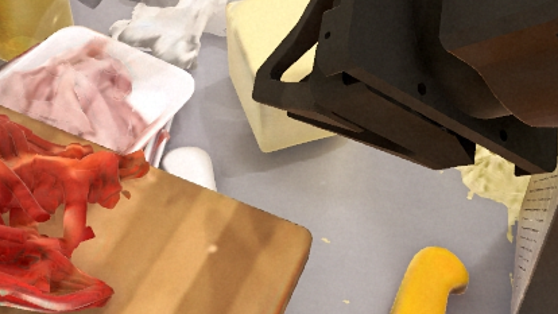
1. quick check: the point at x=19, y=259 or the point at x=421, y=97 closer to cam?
the point at x=421, y=97
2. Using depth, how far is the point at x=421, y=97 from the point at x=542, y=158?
0.062 m
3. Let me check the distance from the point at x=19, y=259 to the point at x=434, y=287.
0.245 m
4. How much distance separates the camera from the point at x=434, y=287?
0.436 m
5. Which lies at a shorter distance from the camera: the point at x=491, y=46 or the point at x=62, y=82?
the point at x=491, y=46
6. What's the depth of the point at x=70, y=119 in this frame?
0.496 m
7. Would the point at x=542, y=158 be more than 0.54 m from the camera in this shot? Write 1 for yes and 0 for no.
0
